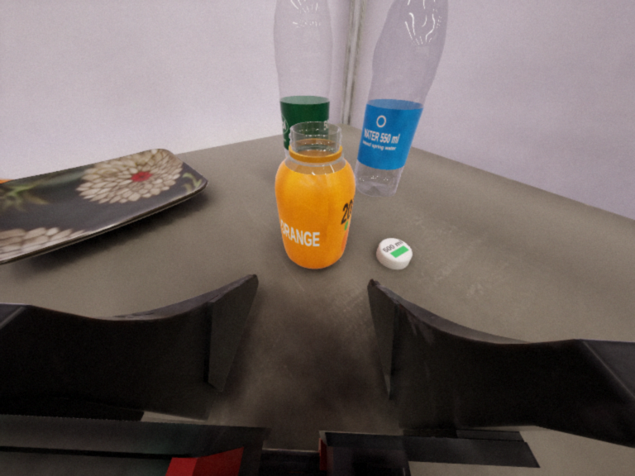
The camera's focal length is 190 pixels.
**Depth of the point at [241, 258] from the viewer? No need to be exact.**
0.19 meters.

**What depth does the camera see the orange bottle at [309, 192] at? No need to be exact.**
0.12 meters.

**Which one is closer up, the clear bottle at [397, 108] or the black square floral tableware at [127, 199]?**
The clear bottle.

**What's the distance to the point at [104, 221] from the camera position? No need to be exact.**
0.22 meters.

